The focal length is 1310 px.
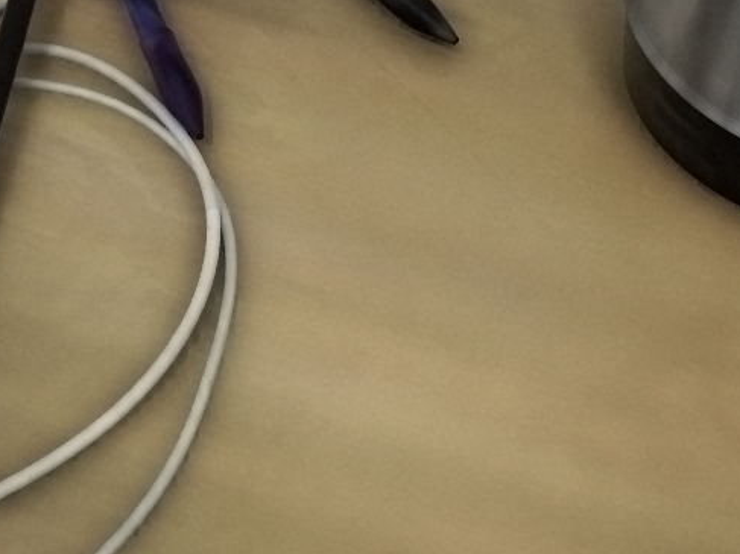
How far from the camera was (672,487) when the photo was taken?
1.075 feet

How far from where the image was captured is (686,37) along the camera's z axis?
1.182 ft

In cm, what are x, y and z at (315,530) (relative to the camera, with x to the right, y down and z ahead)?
(-1.3, 6.2, 31.8)

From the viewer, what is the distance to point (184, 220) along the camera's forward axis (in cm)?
37.8

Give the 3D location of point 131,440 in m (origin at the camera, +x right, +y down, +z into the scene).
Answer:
(-0.061, 0.042, 0.333)

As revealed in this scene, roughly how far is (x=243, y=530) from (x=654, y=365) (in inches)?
4.63

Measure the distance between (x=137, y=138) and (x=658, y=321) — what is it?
163 mm

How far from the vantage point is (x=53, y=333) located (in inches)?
13.89

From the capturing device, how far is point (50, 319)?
0.356 meters

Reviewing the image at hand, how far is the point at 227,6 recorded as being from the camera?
0.434 m

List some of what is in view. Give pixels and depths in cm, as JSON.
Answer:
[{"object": "purple pen", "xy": [163, 69], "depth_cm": 39.8}, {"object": "thin white cable", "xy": [198, 413], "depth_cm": 33.4}]

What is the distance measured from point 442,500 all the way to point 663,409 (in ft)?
0.211

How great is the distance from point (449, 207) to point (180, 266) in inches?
3.13

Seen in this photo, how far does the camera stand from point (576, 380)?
1.137 feet

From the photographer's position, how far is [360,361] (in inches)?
13.74
